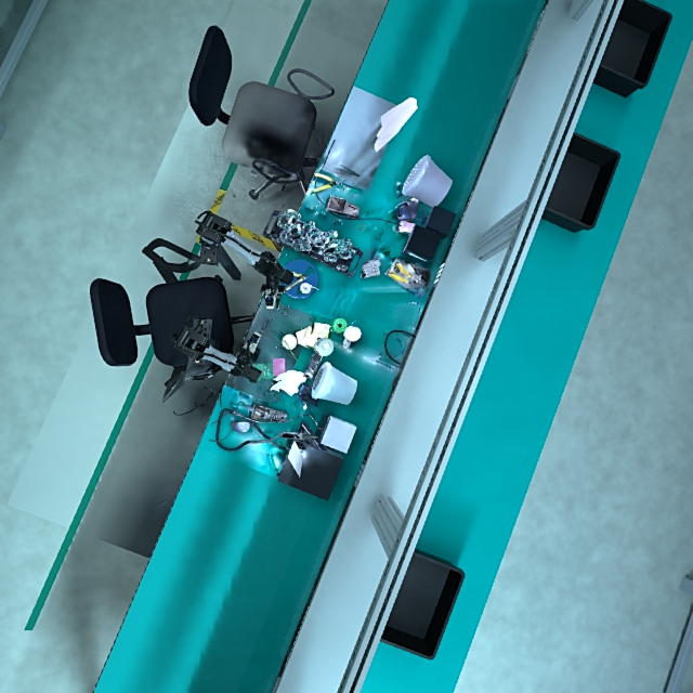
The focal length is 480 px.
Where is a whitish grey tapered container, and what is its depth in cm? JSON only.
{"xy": [324, 389], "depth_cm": 207.2}
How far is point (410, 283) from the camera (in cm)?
229.1
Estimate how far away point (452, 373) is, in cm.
173.3
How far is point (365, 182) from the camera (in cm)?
229.5
